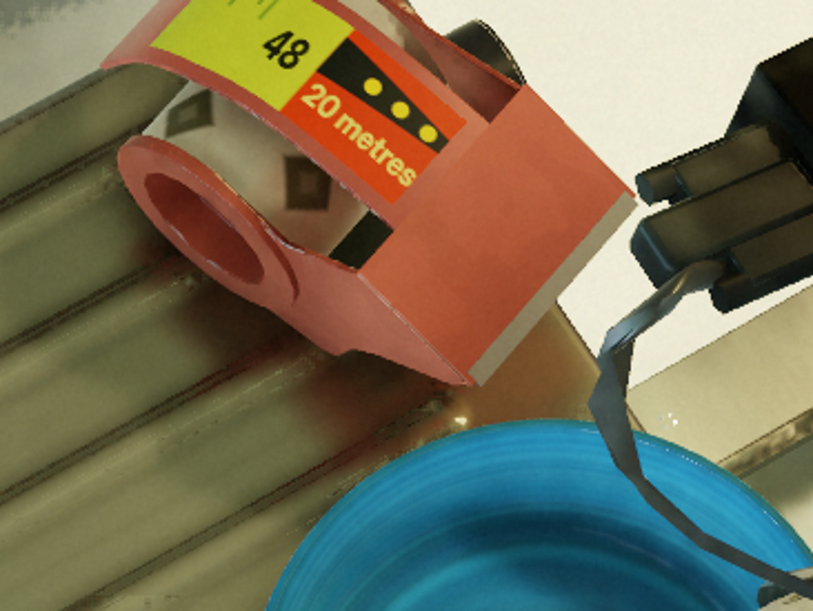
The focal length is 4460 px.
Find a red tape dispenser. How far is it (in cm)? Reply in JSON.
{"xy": [407, 121], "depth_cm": 87.9}
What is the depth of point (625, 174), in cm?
121.5
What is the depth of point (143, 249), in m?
0.933
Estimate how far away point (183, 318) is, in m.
0.926
